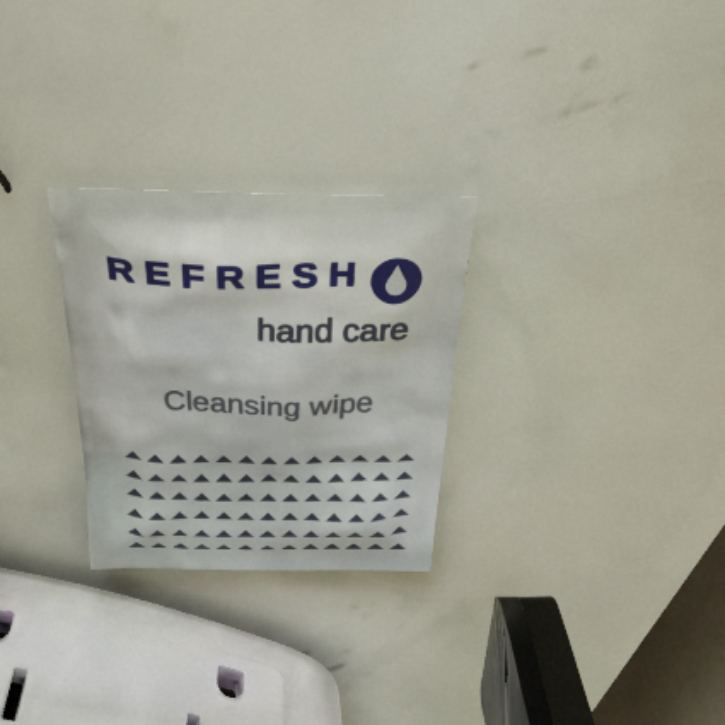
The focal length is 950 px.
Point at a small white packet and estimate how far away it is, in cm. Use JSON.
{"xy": [246, 405], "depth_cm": 16.2}
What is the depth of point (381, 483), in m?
0.172
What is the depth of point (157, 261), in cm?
14.8
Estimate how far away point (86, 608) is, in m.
0.182
